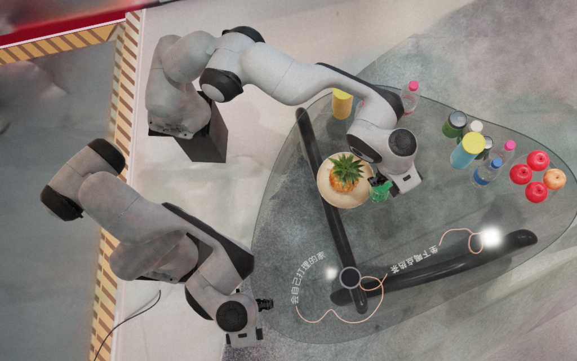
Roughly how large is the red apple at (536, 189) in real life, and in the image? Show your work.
Real span ≈ 7.0 cm
Endpoints: (536, 181), (536, 202)
Span in the image = 202 - 181 = 21 px
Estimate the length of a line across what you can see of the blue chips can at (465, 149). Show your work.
Real span ≈ 7.0 cm
Endpoints: (459, 143), (474, 158)
Span in the image = sqrt((474 - 459)^2 + (158 - 143)^2) = 21 px
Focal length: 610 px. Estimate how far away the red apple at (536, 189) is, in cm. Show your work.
Depth = focal length * real span / span in the image = 610 * 7.0 / 21 = 203.3 cm
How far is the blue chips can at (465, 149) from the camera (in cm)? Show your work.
Depth = focal length * real span / span in the image = 610 * 7.0 / 21 = 203.3 cm
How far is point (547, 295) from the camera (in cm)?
230.2
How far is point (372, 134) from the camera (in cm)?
147.6
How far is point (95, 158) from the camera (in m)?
1.402
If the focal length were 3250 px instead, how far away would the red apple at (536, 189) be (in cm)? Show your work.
Depth = focal length * real span / span in the image = 3250 * 7.0 / 21 = 1083.3 cm
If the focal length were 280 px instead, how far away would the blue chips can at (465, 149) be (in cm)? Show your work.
Depth = focal length * real span / span in the image = 280 * 7.0 / 21 = 93.3 cm
